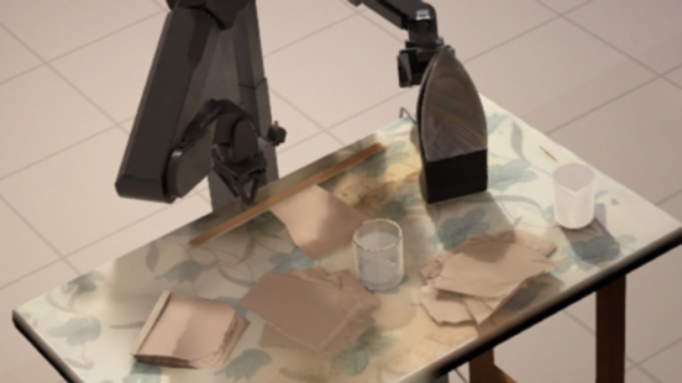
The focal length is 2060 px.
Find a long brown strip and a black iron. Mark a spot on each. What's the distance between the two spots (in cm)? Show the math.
Long brown strip: pixel (308, 183), depth ≈ 388.8 cm
Black iron: pixel (456, 176), depth ≈ 377.0 cm
Difference across the image ≈ 26.6 cm
Depth difference = 388.8 − 377.0 = 11.8 cm
Straight-line distance = √(difference across the image² + depth difference²) = √(26.6² + 11.8²) = 29.1 cm
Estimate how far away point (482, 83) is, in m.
5.472
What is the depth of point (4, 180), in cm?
539.3
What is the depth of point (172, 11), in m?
3.476
